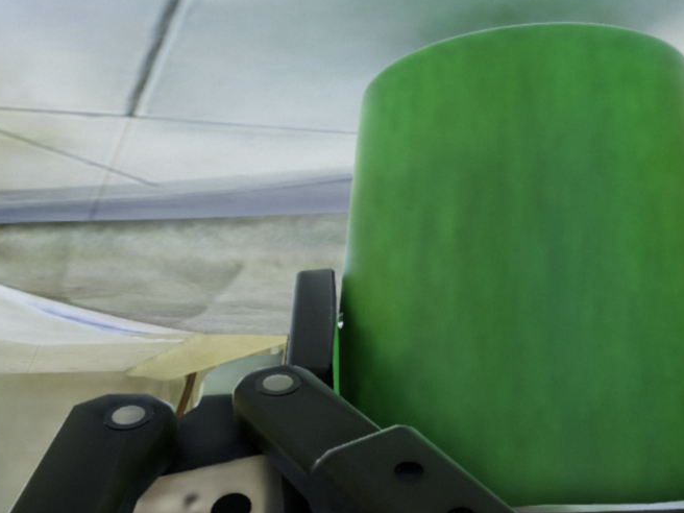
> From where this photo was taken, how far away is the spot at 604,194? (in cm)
13.2
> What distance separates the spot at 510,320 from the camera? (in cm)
12.8
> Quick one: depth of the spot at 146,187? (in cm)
27.1
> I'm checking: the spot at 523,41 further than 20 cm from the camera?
no
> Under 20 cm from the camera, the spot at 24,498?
yes
